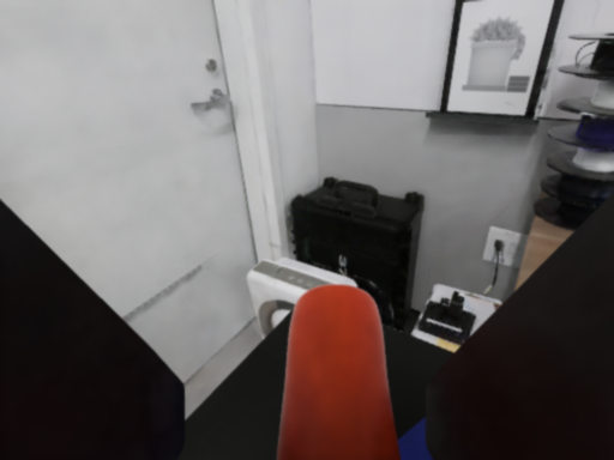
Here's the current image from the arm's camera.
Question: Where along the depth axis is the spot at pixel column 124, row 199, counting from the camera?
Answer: ~979 mm.

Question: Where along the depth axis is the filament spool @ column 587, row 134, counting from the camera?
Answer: ~773 mm.

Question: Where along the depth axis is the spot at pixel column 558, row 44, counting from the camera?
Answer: ~915 mm.

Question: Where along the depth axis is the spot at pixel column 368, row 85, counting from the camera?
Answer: ~1254 mm.

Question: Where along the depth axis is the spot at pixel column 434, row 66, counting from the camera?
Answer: ~1104 mm.

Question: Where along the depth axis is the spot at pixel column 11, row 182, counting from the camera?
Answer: ~760 mm.

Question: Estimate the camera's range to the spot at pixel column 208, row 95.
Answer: ~1127 mm.

